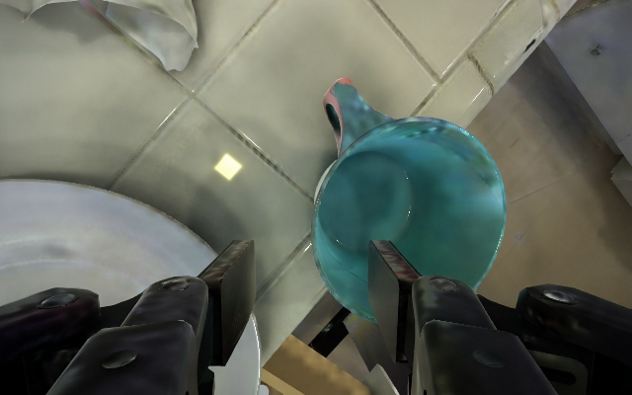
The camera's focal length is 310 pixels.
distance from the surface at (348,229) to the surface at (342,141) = 8.3 cm
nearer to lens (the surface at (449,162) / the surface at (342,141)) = the surface at (342,141)
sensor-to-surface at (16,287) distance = 16.0 cm
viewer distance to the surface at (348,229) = 19.8 cm
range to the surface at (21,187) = 13.9 cm
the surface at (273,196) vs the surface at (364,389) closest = the surface at (273,196)
